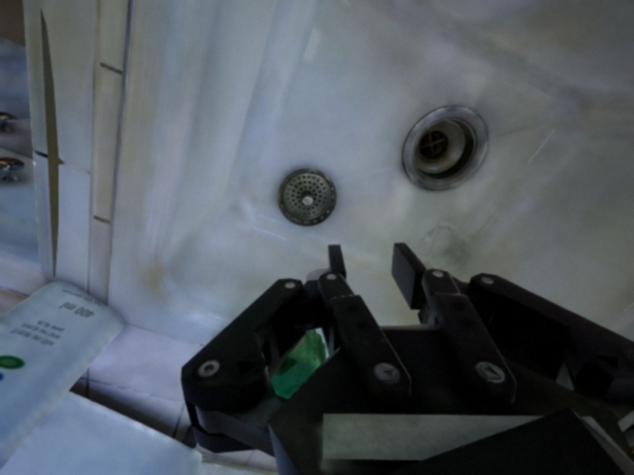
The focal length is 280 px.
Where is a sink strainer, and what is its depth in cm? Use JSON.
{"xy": [309, 194], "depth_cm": 40.1}
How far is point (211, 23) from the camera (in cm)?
17.1
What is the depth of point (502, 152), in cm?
38.4
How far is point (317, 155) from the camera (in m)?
0.390
